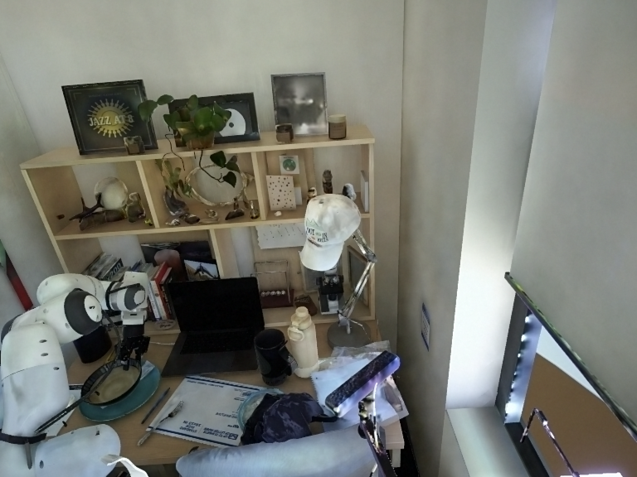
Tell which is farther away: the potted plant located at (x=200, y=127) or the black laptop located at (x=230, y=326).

the black laptop

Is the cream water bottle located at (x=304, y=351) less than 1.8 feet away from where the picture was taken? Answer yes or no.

no

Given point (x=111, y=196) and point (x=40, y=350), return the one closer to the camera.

point (x=40, y=350)

